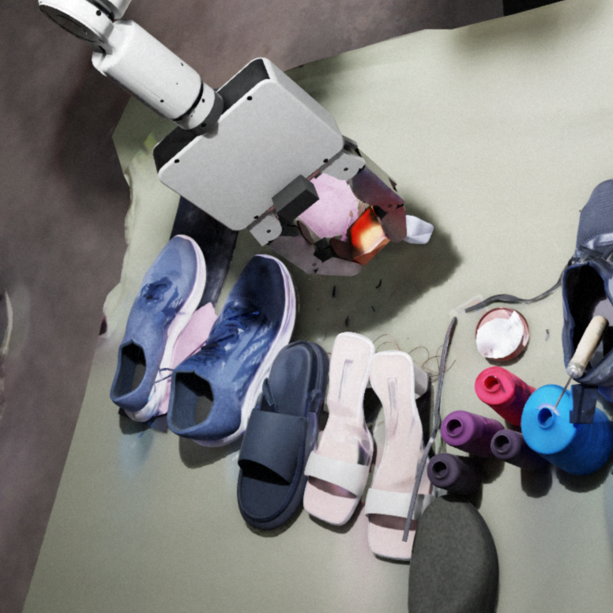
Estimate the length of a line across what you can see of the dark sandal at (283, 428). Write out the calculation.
Physical size: about 24.2 cm
Endpoints: (257, 529), (306, 341)
Apparent size = sqrt((306 - 257)^2 + (529 - 341)^2) = 194 px
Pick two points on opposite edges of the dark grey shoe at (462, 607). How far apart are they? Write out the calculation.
Physical size: about 9.6 cm
Endpoints: (407, 607), (495, 607)
Apparent size = 495 - 407 = 88 px
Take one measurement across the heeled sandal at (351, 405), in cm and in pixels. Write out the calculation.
Physical size: about 22.7 cm
Endpoints: (325, 521), (367, 338)
Apparent size = sqrt((367 - 325)^2 + (521 - 338)^2) = 188 px
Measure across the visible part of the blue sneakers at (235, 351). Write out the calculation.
Physical size: about 25.8 cm
Endpoints: (188, 438), (283, 264)
Apparent size = sqrt((283 - 188)^2 + (438 - 264)^2) = 198 px
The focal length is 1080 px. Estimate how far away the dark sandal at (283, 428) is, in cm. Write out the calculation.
Depth = focal length * physical size / apparent size = 1080 * 24.2 / 194 = 134.7 cm
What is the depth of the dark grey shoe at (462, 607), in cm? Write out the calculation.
Depth = focal length * physical size / apparent size = 1080 * 9.6 / 88 = 117.8 cm
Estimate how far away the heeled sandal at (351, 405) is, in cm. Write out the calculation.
Depth = focal length * physical size / apparent size = 1080 * 22.7 / 188 = 130.4 cm
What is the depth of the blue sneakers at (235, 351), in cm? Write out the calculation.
Depth = focal length * physical size / apparent size = 1080 * 25.8 / 198 = 140.7 cm
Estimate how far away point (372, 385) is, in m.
1.251
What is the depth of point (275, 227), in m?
1.140
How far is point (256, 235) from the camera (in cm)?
114.1
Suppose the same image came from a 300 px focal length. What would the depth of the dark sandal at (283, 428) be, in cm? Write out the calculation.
Depth = focal length * physical size / apparent size = 300 * 24.2 / 194 = 37.4 cm
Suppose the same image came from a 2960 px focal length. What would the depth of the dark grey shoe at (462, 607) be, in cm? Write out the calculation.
Depth = focal length * physical size / apparent size = 2960 * 9.6 / 88 = 322.9 cm
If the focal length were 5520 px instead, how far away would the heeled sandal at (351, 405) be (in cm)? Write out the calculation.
Depth = focal length * physical size / apparent size = 5520 * 22.7 / 188 = 666.5 cm
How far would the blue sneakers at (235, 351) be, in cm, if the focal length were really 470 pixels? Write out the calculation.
Depth = focal length * physical size / apparent size = 470 * 25.8 / 198 = 61.2 cm
